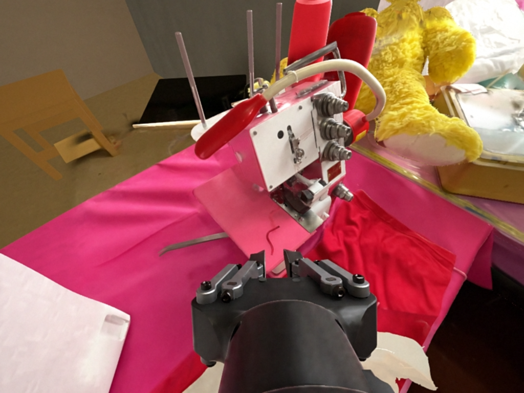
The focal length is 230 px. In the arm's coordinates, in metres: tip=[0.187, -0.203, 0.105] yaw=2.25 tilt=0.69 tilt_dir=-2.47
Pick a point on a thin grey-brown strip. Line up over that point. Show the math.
Thin grey-brown strip: at (205, 240)
Where the gripper would land: (274, 263)
Gap right in the image ≈ -0.106 m
Gap up in the image ≈ 0.073 m
Image right, in the arm's axes = (cos(yaw), sin(yaw)) = (cos(2.25), sin(2.25)) = (-0.628, 0.778)
Image up, in the arm's axes = (-sin(yaw), cos(yaw)) = (-0.778, -0.628)
Move = gap right × image right + gap up × image up = -0.106 × (-0.628, 0.778) + 0.073 × (-0.778, -0.628) = (0.010, -0.128) m
New position = tip + move = (0.187, -0.203) + (0.010, -0.128) = (0.197, -0.331) m
Length of the move = √(0.010² + (-0.128)²) = 0.128 m
Lined up before the move (within 0.02 m)? 0.128 ≥ 0.02, so no
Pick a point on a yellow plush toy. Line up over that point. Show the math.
Yellow plush toy: at (399, 78)
Where the gripper would land: (274, 263)
Gap right in the image ≈ 0.250 m
Gap up in the image ≈ 0.320 m
Image right, in the arm's axes = (cos(yaw), sin(yaw)) = (cos(2.25), sin(2.25)) = (-0.628, 0.778)
Image up, in the arm's axes = (-sin(yaw), cos(yaw)) = (-0.778, -0.628)
Move = gap right × image right + gap up × image up = 0.250 × (-0.628, 0.778) + 0.320 × (-0.778, -0.628) = (-0.406, -0.006) m
New position = tip + move = (0.187, -0.203) + (-0.406, -0.006) = (-0.219, -0.209) m
Length of the move = √((-0.406)² + (-0.006)²) = 0.406 m
Lined up before the move (within 0.02 m)? 0.406 ≥ 0.02, so no
